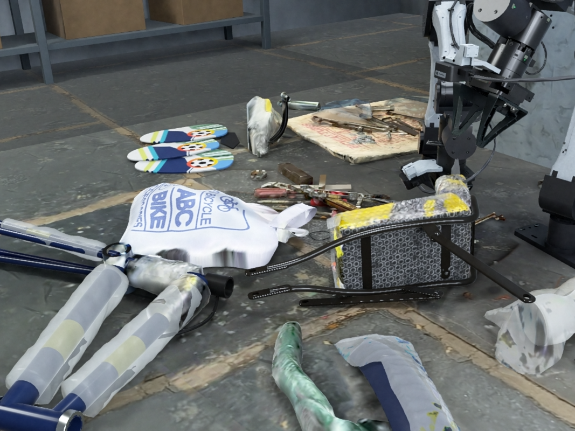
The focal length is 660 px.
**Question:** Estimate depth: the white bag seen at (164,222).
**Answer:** 4 feet

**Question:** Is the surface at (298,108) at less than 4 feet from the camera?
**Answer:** nope

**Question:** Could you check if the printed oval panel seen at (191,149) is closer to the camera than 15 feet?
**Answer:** yep

